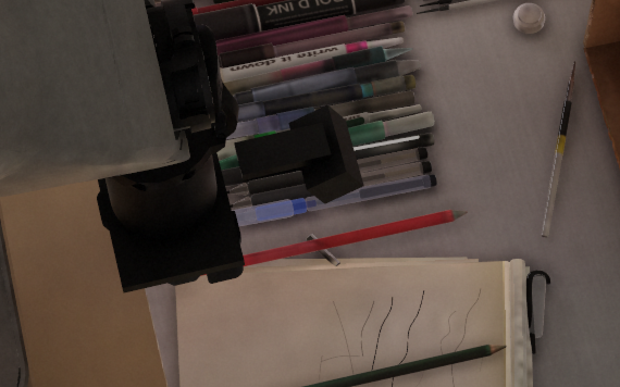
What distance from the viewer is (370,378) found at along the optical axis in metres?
1.521

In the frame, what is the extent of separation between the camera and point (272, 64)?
1625 millimetres

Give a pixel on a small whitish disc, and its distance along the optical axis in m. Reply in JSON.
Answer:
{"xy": [528, 21], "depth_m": 1.635}

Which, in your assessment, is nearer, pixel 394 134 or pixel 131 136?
pixel 131 136

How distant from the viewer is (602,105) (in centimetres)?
160.9

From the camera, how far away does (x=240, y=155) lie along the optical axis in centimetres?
142.9

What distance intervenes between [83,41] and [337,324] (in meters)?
0.387

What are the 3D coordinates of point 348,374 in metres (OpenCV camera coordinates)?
(0.022, 0.102, 1.526)

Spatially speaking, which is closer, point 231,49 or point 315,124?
point 315,124

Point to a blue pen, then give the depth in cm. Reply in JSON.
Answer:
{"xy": [395, 187], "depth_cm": 158.0}

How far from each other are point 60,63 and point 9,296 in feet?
3.081

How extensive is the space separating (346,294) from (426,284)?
0.046 meters

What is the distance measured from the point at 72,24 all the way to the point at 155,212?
221mm

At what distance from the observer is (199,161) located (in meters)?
1.370

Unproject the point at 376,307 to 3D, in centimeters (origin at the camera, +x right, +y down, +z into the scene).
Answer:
(3.8, 6.5, 154.7)

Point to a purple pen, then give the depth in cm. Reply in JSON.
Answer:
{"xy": [264, 38], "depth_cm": 163.3}

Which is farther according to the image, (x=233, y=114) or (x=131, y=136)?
(x=233, y=114)

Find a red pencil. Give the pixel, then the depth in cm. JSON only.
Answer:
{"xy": [425, 221], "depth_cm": 153.8}

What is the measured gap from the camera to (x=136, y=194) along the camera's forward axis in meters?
1.384

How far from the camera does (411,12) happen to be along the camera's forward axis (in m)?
1.644

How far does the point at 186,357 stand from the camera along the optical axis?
1532mm
